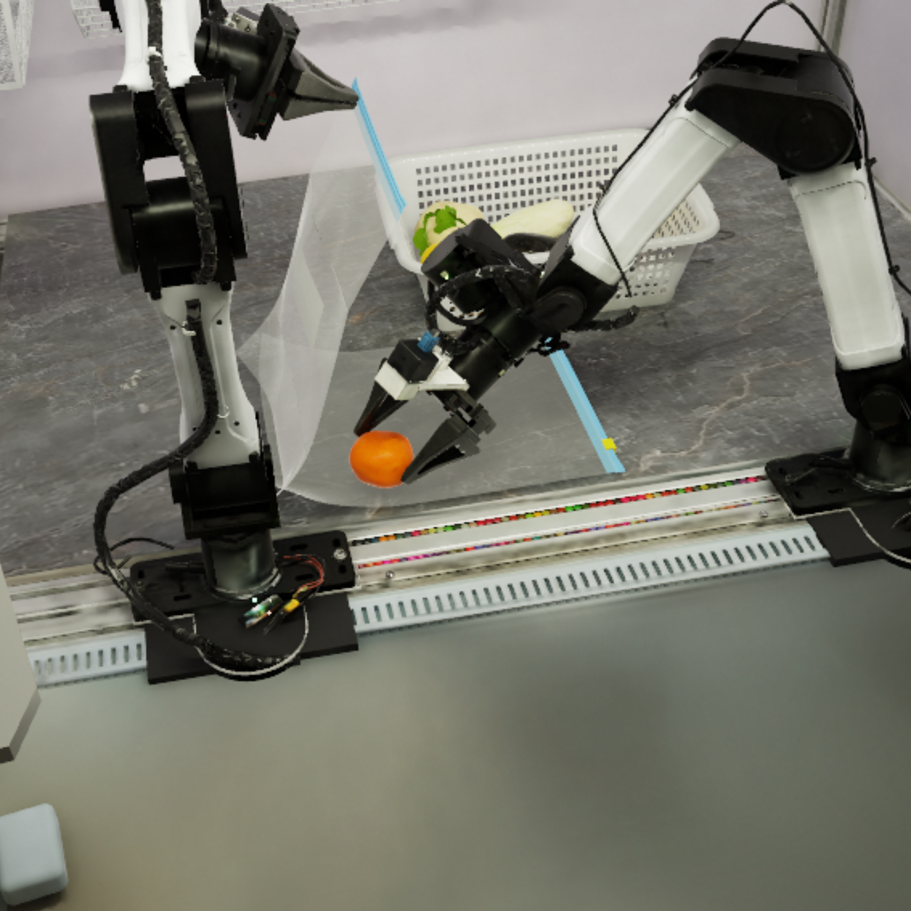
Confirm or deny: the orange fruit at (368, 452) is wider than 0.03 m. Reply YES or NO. YES
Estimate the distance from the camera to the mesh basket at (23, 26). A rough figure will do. 1.4 m
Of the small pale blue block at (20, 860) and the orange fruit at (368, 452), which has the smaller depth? the small pale blue block
